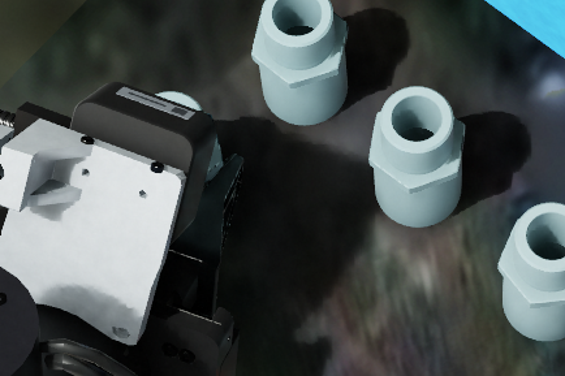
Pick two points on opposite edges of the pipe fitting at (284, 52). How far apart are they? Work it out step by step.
Real span ≈ 3.3 cm
Edge pixels: (251, 52), (344, 54)
Apparent span = √((344 − 251)² + (54 − 52)²) = 93 px
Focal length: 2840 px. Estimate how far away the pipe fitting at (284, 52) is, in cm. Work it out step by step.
Distance from the camera = focal length × real span / apparent span = 2840 × 3.3 / 93 = 100.8 cm
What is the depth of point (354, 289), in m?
1.007
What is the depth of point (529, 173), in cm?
102.5
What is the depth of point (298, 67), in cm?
99.5
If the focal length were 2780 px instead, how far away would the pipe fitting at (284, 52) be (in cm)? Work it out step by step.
Distance from the camera = focal length × real span / apparent span = 2780 × 3.3 / 93 = 98.6 cm
